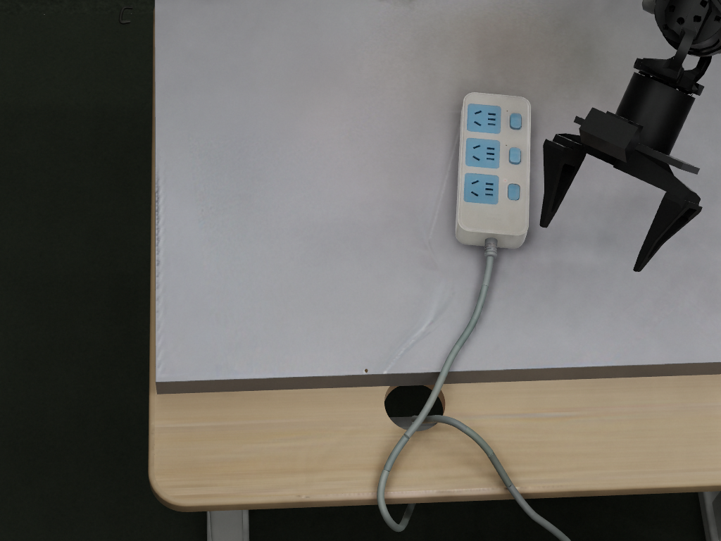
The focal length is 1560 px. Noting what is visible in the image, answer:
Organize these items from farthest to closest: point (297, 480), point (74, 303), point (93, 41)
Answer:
1. point (93, 41)
2. point (74, 303)
3. point (297, 480)

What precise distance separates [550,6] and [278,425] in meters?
0.57

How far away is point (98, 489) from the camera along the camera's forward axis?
2.11m

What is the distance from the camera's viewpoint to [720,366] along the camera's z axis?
1.52 meters

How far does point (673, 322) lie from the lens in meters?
1.53

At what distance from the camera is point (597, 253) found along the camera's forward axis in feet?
5.11

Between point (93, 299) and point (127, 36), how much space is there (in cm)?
47.7

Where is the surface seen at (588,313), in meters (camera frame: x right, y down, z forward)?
(0.223, 0.042, 1.525)

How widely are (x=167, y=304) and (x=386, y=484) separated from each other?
0.27 meters

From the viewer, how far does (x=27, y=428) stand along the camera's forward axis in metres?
2.15

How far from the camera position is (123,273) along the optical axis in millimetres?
2276

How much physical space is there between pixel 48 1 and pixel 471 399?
4.272ft

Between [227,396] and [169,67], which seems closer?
[227,396]

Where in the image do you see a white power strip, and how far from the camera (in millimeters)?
(505, 194), 1550 millimeters

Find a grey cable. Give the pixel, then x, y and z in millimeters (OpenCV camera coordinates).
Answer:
(430, 418), at (66, 138, 1456)

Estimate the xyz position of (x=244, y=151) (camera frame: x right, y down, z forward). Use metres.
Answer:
(-0.119, -0.122, 1.594)

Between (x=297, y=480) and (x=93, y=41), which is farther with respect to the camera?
(x=93, y=41)

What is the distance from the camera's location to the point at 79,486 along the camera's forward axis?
2.11 metres

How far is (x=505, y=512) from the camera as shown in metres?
2.13
